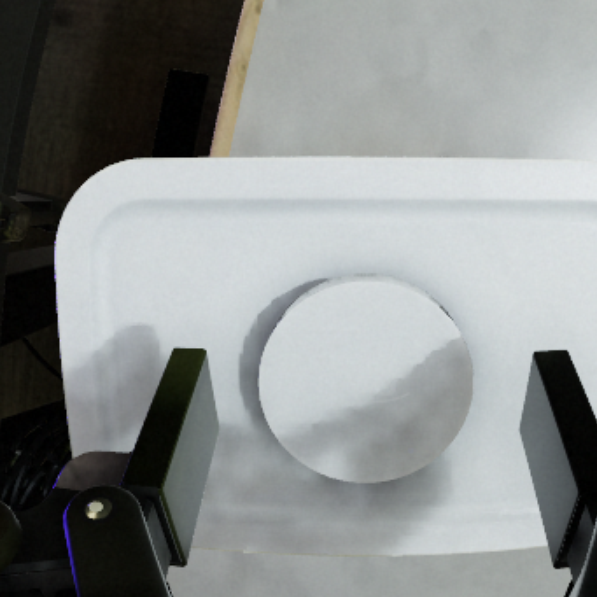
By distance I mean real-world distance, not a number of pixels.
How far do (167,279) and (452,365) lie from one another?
0.07 meters

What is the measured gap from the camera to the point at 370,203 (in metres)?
0.14

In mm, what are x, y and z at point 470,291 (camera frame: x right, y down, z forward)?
(41, -1, 148)

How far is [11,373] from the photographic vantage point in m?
1.17

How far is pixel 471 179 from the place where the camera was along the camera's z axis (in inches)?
5.55

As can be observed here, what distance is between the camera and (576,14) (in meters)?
0.28

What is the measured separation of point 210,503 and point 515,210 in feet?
0.36

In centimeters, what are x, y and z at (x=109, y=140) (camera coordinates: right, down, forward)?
(-34.5, -27.5, 107.1)

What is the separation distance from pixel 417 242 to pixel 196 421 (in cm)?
6.7

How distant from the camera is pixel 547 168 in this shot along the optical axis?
0.14m

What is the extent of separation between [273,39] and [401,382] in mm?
215

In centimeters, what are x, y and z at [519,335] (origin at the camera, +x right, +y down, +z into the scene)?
(5.4, 1.0, 14.8)

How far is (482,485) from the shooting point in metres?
0.16

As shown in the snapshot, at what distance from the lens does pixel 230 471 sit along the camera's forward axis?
162 mm

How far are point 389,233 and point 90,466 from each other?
8.6 centimetres

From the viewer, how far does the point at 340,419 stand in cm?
14.5

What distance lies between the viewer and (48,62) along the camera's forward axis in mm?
1059

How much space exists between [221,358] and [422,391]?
50mm
